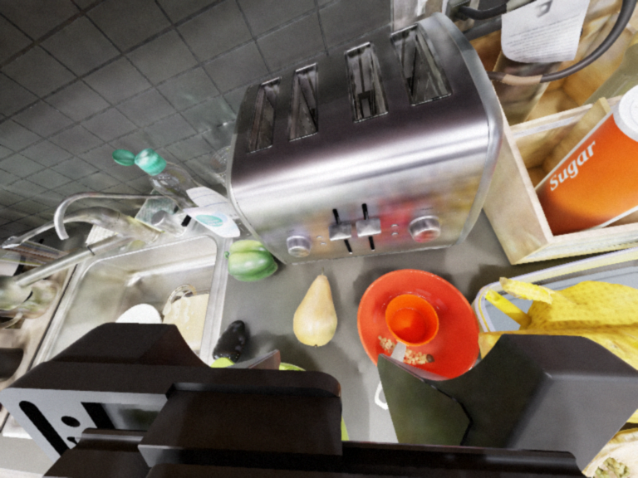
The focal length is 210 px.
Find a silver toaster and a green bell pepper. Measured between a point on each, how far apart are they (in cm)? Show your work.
Silver toaster: pixel (306, 192), depth ~ 23.1 cm
Green bell pepper: pixel (246, 262), depth ~ 35.2 cm
Gap in the image plane ~ 14.3 cm
Depth gap = 35.2 - 23.1 = 12.1 cm
Distance = sqrt(gap in the image plane**2 + depth gap**2) = sqrt(14.3**2 + 12.1**2) = 18.7 cm
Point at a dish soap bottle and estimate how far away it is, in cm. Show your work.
Location: (214, 203)
Edges: (158, 173), (249, 235)
Apparent span = sqrt((249 - 158)**2 + (235 - 173)**2) = 110 px
Physical span ~ 19.6 cm
Depth = focal length * physical span / apparent span = 210 * 19.6 / 110 = 37.4 cm
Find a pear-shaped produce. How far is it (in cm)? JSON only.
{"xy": [309, 329], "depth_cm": 28.8}
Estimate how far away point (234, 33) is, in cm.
30.5
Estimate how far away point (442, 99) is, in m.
0.19
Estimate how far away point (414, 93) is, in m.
0.32
